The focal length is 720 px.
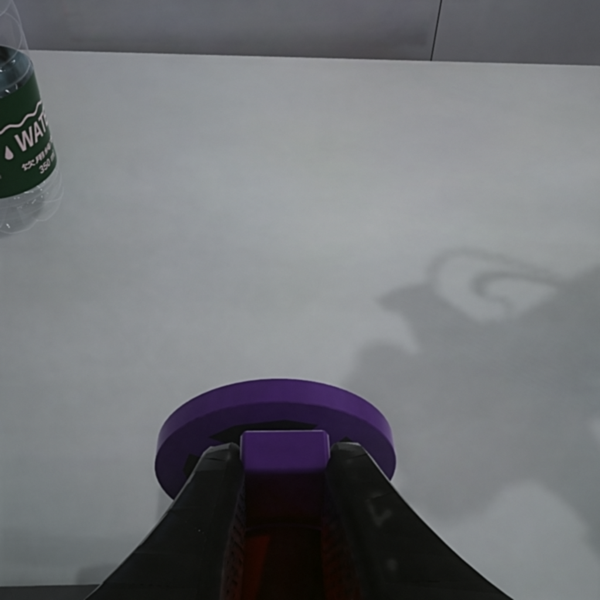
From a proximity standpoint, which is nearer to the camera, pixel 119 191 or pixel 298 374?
pixel 298 374

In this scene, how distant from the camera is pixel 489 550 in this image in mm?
279

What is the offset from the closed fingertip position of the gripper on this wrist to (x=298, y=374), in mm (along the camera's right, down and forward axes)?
(2, 2, 214)

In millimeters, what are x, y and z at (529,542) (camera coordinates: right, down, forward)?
(90, 95, 282)

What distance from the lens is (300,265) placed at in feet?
1.27

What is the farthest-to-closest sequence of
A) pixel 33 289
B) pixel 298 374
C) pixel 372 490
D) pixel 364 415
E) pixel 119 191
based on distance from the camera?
pixel 119 191 > pixel 33 289 > pixel 298 374 > pixel 364 415 > pixel 372 490

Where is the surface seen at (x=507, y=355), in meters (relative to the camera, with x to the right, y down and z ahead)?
(0.100, 0.027, 0.347)

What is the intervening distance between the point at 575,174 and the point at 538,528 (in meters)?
0.25

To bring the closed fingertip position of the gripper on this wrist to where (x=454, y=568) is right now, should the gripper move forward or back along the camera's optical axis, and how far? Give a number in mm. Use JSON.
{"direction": "back", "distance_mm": 40}

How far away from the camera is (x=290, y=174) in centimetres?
44.2

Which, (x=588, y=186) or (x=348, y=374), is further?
(x=588, y=186)

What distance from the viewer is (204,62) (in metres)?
0.53

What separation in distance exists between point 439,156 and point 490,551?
0.26m

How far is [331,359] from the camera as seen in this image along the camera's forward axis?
1.123 ft

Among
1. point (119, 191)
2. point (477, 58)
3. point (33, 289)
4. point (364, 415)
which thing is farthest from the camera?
point (477, 58)

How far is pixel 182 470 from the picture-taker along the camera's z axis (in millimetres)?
214

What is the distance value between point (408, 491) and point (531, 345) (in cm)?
10.5

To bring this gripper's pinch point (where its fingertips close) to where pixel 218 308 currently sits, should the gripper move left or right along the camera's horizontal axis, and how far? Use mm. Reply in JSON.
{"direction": "left", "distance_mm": 38}

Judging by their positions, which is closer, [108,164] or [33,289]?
[33,289]

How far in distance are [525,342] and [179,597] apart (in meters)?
0.30

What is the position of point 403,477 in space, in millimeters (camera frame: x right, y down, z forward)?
(43, 74, 300)

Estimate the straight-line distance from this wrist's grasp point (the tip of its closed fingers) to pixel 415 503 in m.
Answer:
0.18

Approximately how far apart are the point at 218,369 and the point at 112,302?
7.0 centimetres

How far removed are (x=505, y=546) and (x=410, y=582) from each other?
223 mm

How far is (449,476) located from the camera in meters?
0.30

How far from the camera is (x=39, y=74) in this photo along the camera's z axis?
514mm

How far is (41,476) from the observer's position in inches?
11.63
